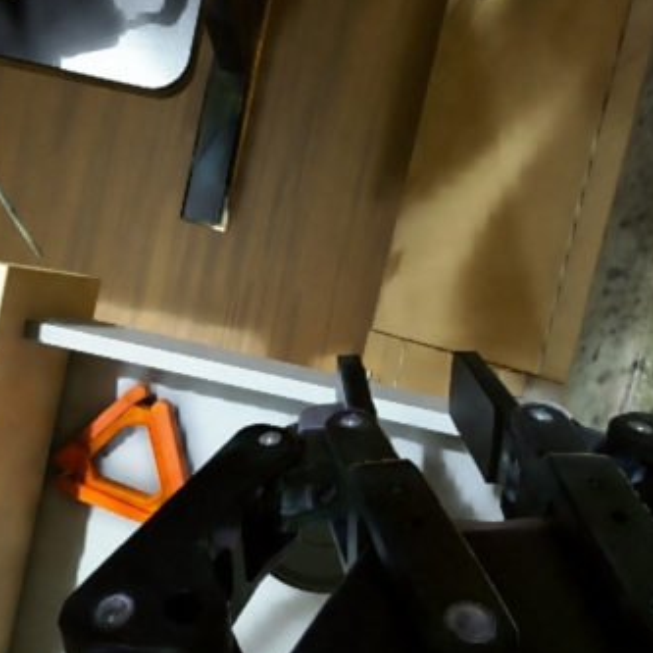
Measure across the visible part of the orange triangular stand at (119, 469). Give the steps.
Actual span ≈ 7.2 cm
Edge pixels: (84, 501), (176, 420)
Apparent span = √((176 - 84)² + (501 - 420)²) = 123 px
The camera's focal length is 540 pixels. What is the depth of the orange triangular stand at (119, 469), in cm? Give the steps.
Distance = focal length · actual span / apparent span = 540 · 7.2 / 123 = 31.6 cm
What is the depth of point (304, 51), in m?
1.03
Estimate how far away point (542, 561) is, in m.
0.08
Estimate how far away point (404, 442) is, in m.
0.33
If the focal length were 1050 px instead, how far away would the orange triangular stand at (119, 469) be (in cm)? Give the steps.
Distance = focal length · actual span / apparent span = 1050 · 7.2 / 123 = 61.5 cm
